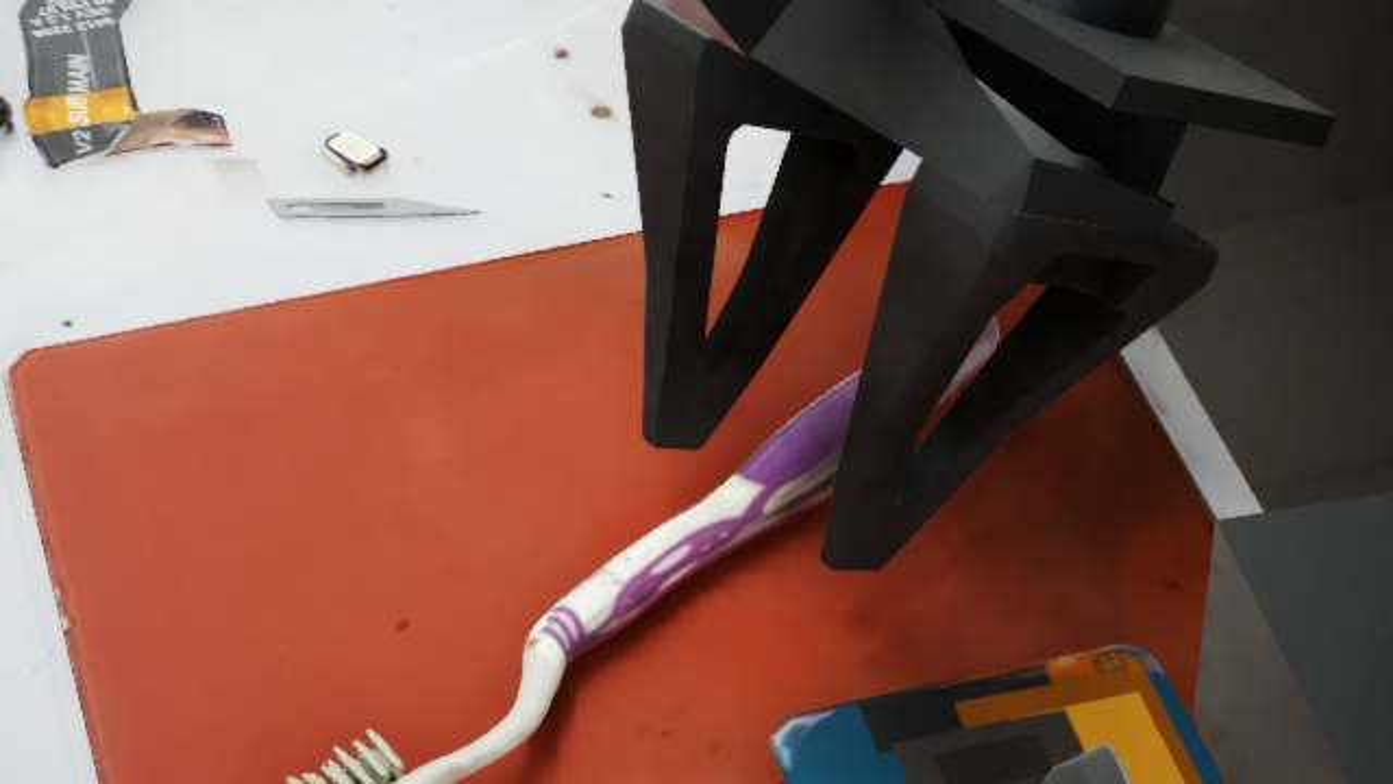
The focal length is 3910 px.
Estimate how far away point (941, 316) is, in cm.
61.7
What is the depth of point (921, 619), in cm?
67.2
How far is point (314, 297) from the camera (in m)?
0.742
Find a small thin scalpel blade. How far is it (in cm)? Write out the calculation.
Location: (410, 210)
Endpoints: (272, 209), (469, 209)
Apparent size = 469 - 272 = 197 px
True size ~ 3.9 cm
Distance = focal length * true size / apparent size = 3910 * 3.9 / 197 = 77.4 cm
